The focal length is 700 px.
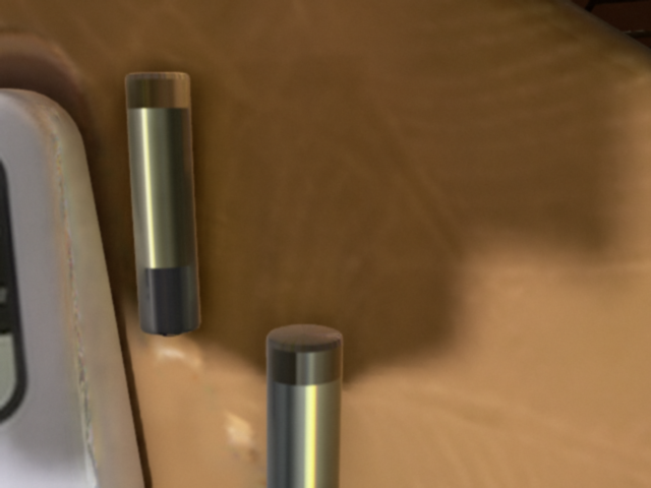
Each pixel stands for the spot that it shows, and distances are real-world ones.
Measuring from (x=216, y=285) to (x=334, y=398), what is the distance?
0.041m

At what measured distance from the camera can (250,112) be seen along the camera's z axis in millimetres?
120

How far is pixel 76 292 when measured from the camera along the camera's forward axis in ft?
0.359

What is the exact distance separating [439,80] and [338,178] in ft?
0.078

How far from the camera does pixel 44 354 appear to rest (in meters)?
0.107

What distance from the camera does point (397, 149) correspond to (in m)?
0.120

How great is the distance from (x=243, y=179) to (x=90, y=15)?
38mm

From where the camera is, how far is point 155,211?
114 millimetres

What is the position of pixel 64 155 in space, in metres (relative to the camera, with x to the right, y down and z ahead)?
(-0.042, -0.014, 0.111)

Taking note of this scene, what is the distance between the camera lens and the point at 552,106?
0.385 feet

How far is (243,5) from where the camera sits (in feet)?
0.385

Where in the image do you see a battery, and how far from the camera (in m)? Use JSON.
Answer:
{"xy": [289, 420], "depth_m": 0.092}

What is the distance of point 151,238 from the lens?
0.376 feet

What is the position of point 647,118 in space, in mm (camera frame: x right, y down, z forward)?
(54, -21, 117)

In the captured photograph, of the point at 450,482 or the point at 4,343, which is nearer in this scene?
the point at 4,343

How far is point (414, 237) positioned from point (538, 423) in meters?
0.041
